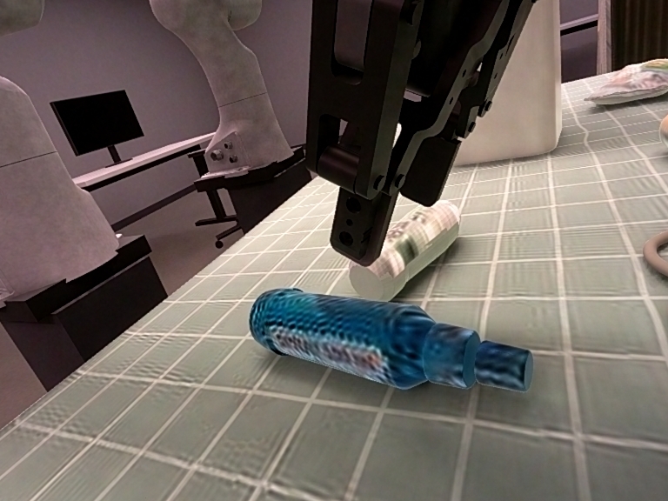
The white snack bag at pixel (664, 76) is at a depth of 22 inches.
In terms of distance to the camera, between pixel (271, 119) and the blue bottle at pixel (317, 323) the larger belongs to pixel (271, 119).
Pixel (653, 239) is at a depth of 10 inches.
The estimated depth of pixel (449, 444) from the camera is 7 inches.
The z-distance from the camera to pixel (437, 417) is 7 inches.
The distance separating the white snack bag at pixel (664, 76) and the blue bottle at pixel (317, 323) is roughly 25 inches.
